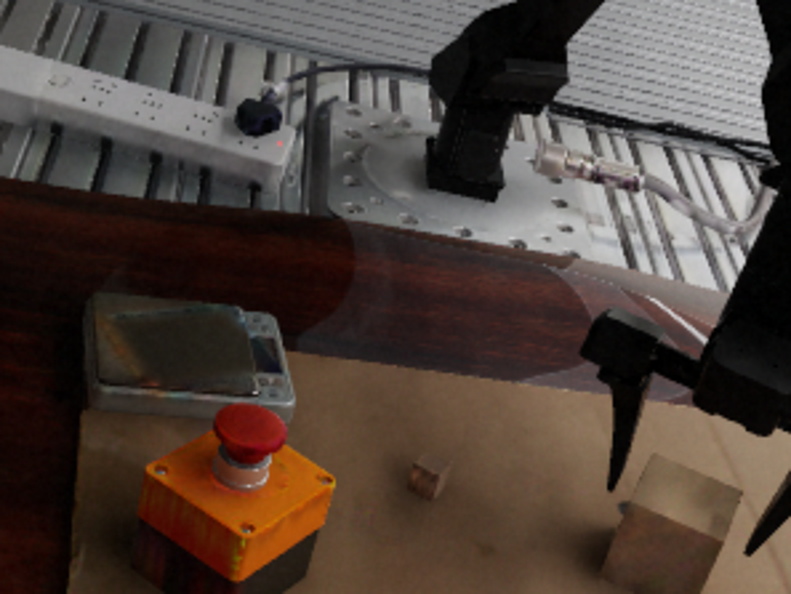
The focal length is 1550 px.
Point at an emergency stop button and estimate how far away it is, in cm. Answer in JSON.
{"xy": [230, 526], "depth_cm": 77.2}
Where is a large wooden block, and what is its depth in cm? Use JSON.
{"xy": [669, 568], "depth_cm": 90.9}
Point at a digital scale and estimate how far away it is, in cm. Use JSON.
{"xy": [131, 339], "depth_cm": 96.6}
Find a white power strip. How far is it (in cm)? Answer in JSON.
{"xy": [75, 99], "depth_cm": 121.4}
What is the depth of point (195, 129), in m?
1.23
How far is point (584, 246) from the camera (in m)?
1.27
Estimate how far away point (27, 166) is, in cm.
116.7
